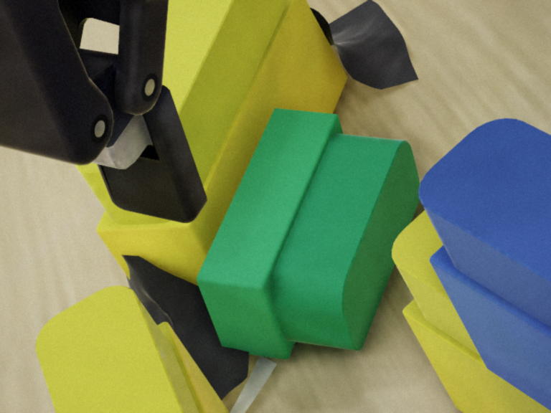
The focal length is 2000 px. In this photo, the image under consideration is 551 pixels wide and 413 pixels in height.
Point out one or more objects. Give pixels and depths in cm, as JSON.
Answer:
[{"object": "green toy block", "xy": [267, 253], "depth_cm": 51.8}]

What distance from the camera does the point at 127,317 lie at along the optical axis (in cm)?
48.1

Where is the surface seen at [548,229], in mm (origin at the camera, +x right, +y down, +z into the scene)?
(53, 4, 389)

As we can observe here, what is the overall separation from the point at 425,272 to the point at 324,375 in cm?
8.3

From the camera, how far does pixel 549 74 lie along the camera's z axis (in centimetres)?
57.1

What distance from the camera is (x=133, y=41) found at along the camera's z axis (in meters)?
0.40

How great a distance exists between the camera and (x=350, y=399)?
0.52 m

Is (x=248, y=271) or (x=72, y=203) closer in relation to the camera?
(x=248, y=271)

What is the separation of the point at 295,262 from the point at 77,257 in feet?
0.35

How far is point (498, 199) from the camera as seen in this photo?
1.314ft

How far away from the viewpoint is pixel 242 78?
1.826ft

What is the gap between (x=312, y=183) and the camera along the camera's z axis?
1.751 ft

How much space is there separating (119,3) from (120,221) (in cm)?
13.9

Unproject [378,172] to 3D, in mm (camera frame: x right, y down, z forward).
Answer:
(27, -9, 531)

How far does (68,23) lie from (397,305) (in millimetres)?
155

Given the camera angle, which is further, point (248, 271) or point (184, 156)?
point (248, 271)

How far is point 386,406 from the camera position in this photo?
1.667 feet

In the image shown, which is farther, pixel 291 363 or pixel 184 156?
pixel 291 363
